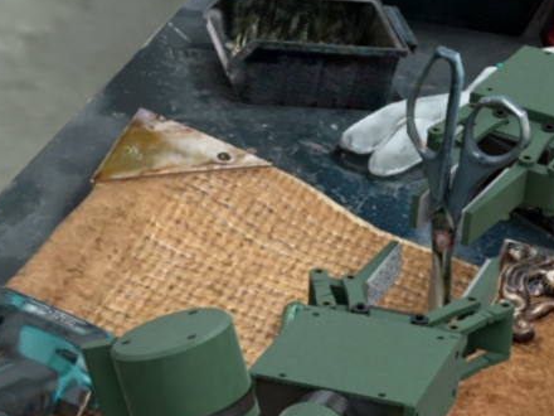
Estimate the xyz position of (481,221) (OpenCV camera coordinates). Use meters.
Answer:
(0.124, 0.008, 1.136)

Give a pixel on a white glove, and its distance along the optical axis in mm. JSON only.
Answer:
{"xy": [397, 148], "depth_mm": 1658}

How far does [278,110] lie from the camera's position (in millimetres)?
1718

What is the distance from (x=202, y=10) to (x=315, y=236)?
420mm

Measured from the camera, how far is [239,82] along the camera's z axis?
66.81 inches

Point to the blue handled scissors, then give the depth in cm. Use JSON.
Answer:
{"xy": [441, 286], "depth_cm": 116.1}

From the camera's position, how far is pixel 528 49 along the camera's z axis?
51.62 inches

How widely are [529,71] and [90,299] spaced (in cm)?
36.1

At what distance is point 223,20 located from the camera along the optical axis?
1.76m

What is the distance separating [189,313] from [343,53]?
0.88 metres

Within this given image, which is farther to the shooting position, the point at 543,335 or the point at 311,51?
the point at 311,51

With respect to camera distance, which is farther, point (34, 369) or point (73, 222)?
point (73, 222)

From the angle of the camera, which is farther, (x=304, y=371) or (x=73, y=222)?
(x=73, y=222)

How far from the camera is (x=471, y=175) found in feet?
3.65

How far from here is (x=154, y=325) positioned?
33.03 inches

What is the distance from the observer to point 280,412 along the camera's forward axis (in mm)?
972

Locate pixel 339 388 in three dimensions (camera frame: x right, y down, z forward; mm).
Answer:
(32, 92, 957)

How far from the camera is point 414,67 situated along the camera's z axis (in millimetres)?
1842

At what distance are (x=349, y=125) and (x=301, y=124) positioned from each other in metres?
0.05
